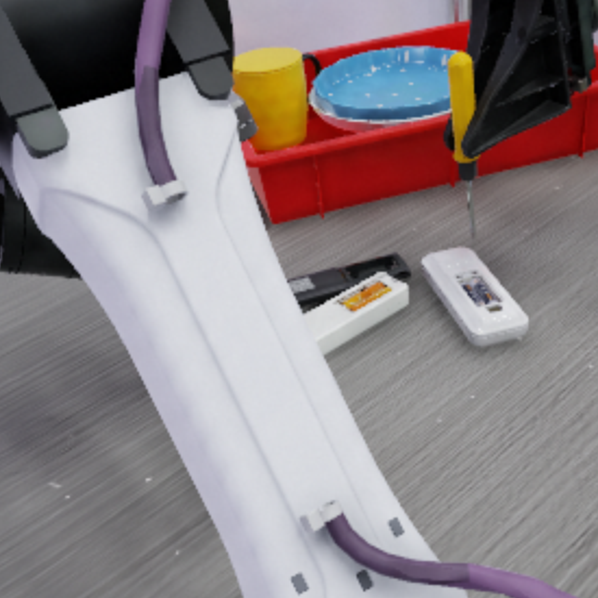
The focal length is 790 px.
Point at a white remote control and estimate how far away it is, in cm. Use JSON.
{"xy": [329, 327], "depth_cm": 63.5}
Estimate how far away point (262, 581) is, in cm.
23.3
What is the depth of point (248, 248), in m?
0.235
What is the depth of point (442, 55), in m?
0.972
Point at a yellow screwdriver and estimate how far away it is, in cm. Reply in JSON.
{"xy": [457, 90], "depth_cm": 53.2}
